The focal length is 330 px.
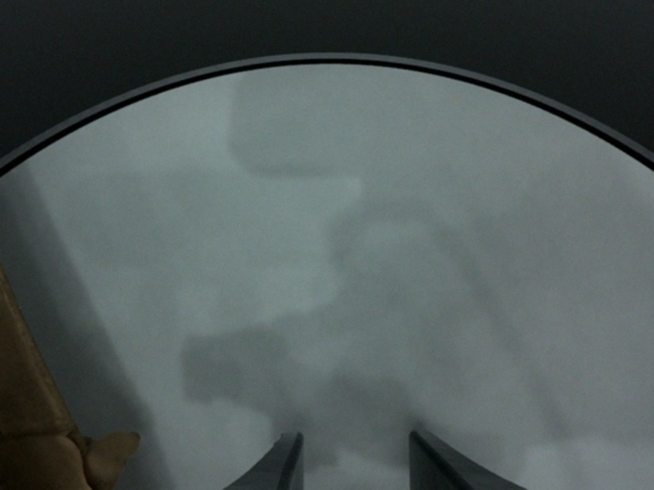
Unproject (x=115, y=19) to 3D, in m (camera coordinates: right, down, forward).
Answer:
(-0.011, -0.012, 0.017)

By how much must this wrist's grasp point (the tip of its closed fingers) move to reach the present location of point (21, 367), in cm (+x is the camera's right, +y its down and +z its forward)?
(-10.0, -3.5, -1.1)

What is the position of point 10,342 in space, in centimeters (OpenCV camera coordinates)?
(-9.3, 2.9, 9.7)

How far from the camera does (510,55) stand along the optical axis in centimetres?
1.5

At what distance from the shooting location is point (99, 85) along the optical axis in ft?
0.048

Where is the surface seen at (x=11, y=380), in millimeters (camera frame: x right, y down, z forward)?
(-94, 41, 99)

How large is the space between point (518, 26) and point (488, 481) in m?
0.088

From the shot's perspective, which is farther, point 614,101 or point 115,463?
point 115,463

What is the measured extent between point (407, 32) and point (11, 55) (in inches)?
0.74

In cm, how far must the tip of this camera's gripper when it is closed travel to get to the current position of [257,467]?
4.3

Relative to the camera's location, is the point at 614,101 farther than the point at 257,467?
No

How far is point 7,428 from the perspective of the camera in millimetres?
102

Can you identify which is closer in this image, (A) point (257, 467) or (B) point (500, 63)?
(B) point (500, 63)

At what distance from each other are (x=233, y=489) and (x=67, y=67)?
7.8 cm

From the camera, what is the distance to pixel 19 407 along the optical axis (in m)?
0.100

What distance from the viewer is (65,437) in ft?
0.312

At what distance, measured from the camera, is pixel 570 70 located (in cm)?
1.5

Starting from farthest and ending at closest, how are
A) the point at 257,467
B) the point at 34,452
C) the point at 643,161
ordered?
the point at 34,452, the point at 257,467, the point at 643,161

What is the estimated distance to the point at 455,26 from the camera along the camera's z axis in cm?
1.6

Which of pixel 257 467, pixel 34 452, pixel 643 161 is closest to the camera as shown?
pixel 643 161

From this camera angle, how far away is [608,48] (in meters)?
0.016

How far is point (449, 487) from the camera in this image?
2.97 inches

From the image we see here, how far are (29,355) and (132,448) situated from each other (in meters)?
0.045

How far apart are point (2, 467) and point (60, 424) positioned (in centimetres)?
3.0
